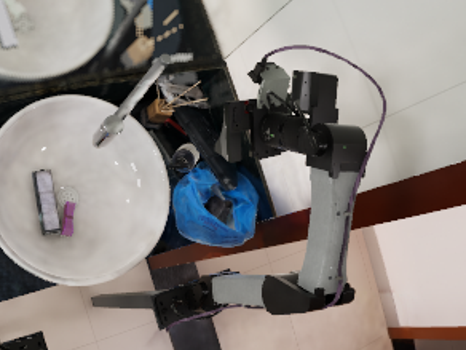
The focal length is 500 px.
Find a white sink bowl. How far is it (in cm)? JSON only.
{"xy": [106, 211], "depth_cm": 118.5}
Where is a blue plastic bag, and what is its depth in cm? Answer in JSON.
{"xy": [241, 203], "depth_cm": 124.6}
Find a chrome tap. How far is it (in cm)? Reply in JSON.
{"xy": [133, 98], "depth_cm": 89.4}
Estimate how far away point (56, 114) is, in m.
1.111
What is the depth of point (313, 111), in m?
0.679
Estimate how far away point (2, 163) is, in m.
1.061
